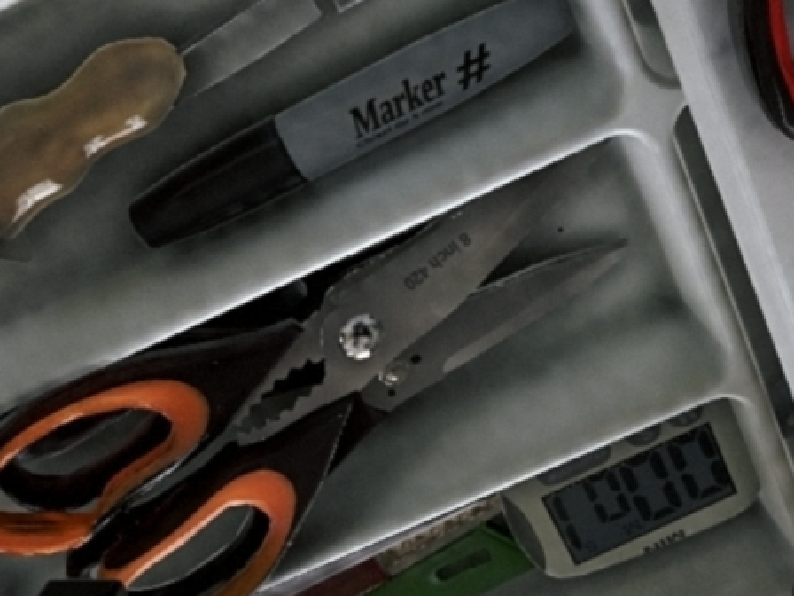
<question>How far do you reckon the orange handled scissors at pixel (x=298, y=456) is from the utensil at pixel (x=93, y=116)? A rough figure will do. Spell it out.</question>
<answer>eleven centimetres</answer>
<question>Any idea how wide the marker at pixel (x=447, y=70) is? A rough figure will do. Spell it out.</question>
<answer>two centimetres</answer>
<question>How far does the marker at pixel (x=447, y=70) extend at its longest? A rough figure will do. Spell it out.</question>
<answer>nine centimetres</answer>
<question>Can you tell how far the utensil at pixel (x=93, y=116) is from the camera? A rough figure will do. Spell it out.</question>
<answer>thirty-three centimetres</answer>
